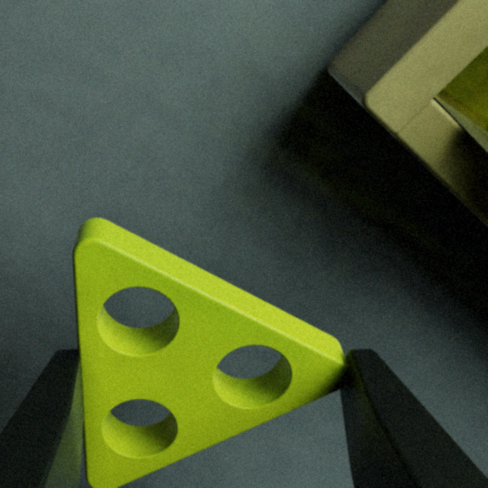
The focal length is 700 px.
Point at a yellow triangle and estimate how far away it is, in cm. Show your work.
Pixel: (107, 354)
Endpoints: (78, 354), (336, 338)
Size in the image = √((336 - 78)² + (354 - 338)²) = 258 px
Physical size ≈ 4.4 cm
Distance from the camera = focal length × physical size / size in the image = 700 × 4.4 / 258 = 11.9 cm
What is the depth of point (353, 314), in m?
0.17
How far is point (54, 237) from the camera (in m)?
0.16
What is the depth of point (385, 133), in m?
0.15
